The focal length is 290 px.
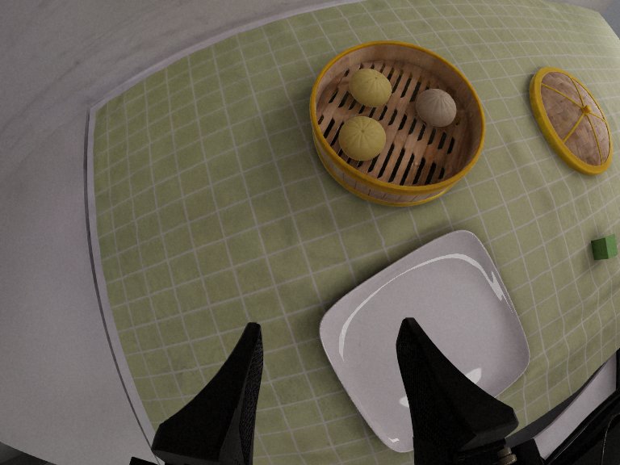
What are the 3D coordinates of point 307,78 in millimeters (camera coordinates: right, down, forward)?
(-3, -230, 386)

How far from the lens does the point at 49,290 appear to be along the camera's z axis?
0.386 meters

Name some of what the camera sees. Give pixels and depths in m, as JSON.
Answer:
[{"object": "bamboo steamer lid", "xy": [582, 141], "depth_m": 0.304}, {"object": "yellow steamed bun", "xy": [362, 144], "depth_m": 0.302}, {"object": "green cube block", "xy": [600, 249], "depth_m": 0.287}, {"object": "bamboo steamer basket", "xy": [471, 105], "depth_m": 0.311}]

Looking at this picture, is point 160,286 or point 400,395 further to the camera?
point 160,286

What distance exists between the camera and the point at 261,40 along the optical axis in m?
0.406

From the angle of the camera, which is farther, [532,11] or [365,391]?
[532,11]

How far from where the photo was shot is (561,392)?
0.911 feet

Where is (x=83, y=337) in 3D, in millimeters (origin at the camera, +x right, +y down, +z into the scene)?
(-395, 184, 366)

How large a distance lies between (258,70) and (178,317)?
387mm

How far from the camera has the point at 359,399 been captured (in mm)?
304

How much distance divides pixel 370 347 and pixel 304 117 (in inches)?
12.38

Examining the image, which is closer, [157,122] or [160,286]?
[160,286]

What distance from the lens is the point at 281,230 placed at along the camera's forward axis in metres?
0.357

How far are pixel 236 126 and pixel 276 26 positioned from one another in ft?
0.702

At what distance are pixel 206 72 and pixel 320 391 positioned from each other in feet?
1.681

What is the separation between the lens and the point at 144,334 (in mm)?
355

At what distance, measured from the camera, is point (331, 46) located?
39.2 centimetres

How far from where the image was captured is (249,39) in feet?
1.341
